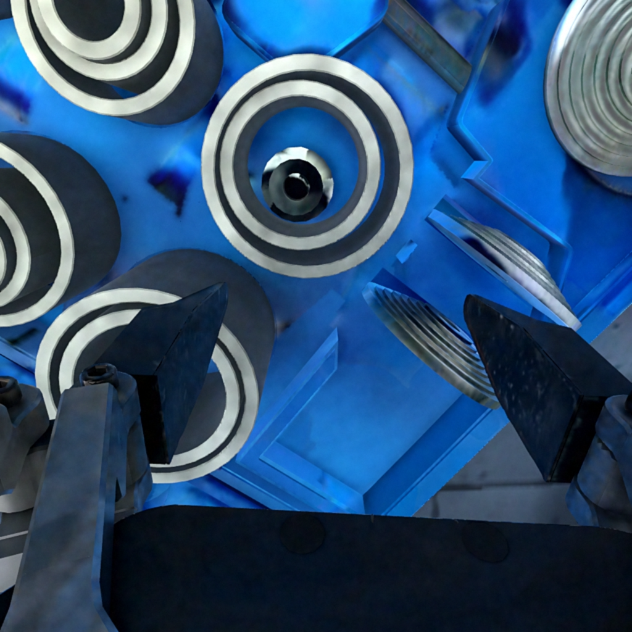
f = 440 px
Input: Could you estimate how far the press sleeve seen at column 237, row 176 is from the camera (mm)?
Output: 185 mm
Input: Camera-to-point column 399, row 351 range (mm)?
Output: 246 mm
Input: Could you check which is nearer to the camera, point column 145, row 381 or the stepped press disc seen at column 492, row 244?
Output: point column 145, row 381
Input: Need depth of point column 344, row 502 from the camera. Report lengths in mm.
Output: 262 mm
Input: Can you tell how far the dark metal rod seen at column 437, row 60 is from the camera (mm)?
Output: 187 mm
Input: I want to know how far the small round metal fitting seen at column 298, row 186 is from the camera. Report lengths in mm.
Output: 202 mm
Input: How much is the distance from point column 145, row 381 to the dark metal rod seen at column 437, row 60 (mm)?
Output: 185 mm
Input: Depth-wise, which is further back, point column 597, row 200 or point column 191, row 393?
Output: point column 597, row 200
